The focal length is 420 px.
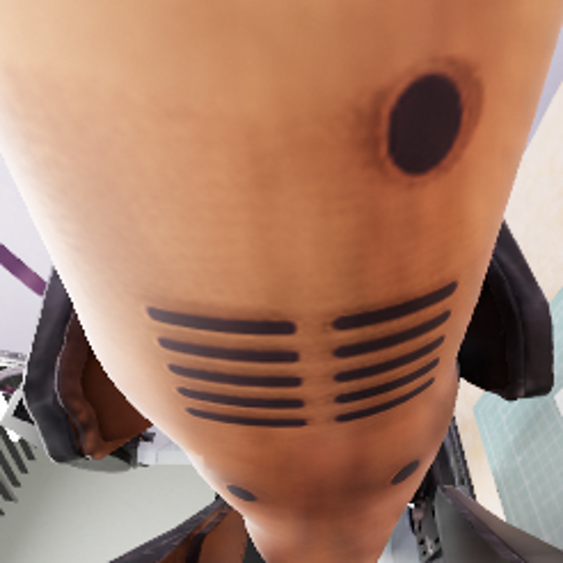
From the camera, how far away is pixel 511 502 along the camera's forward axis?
322 mm

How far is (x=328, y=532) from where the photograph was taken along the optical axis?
2.53 inches

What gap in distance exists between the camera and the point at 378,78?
0.024 m

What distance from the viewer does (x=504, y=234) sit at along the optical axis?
60 mm

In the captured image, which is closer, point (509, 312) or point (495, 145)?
point (495, 145)

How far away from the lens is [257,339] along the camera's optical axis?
3.4 centimetres

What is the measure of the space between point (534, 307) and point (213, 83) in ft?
0.142

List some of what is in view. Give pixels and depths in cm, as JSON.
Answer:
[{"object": "power screwdriver", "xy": [227, 76], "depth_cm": 2.4}]

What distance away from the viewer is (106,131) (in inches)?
1.09

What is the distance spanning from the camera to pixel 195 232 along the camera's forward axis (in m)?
0.029

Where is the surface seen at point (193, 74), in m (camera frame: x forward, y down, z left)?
(0.025, -0.009, 0.004)

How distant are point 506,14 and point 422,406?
0.035 m

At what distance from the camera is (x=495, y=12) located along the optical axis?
24 mm

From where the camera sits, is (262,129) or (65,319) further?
(65,319)

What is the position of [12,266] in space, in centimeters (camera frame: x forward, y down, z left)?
(17.8, 0.0, 9.3)

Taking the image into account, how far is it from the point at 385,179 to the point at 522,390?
0.037m
